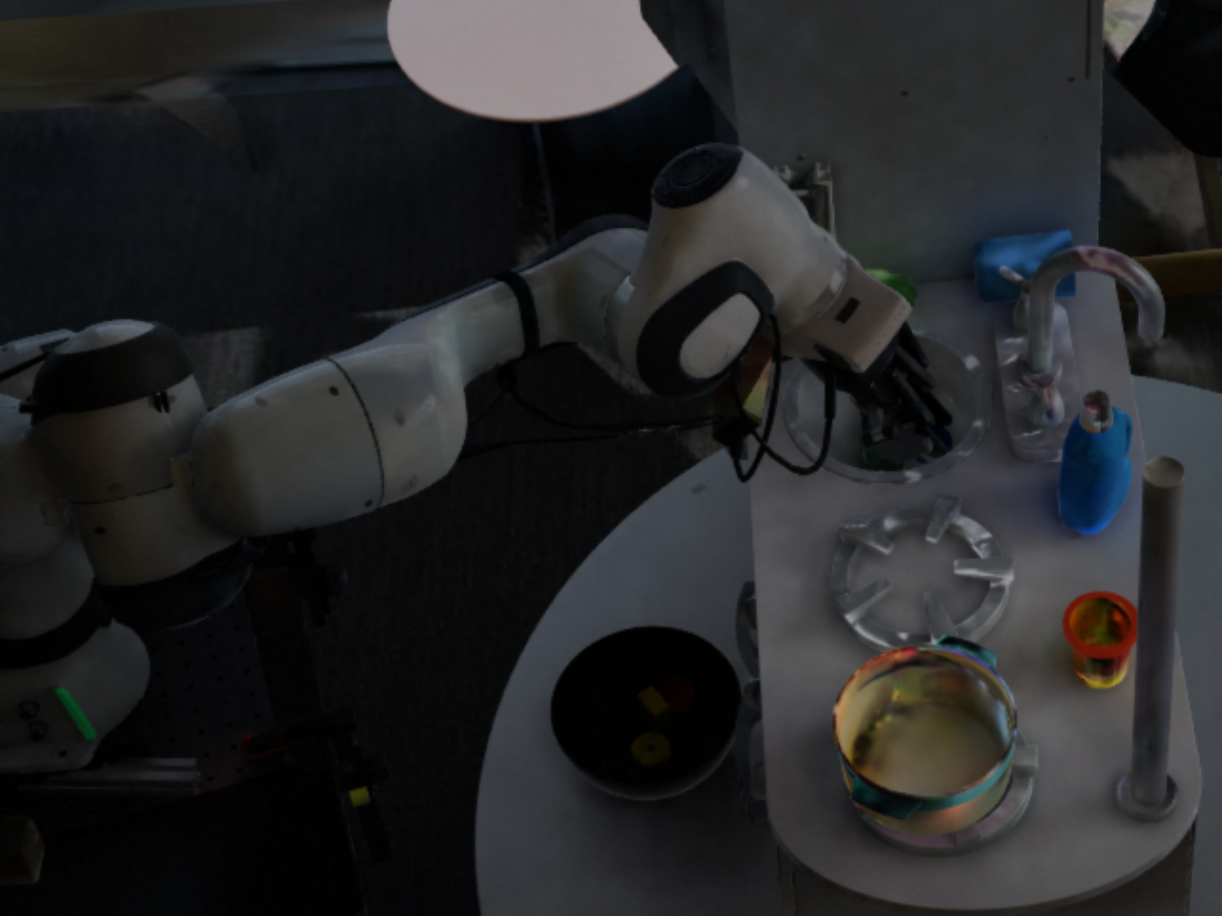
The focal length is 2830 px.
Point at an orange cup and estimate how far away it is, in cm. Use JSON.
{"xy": [1095, 614], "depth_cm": 203.7}
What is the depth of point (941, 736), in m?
1.99
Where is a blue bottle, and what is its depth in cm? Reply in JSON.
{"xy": [1099, 495], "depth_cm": 208.6}
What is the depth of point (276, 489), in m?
1.89
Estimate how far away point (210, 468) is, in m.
1.89
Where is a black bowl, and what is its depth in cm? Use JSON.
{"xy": [593, 732], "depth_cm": 258.3}
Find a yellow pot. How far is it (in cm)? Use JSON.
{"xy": [951, 728], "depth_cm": 199.0}
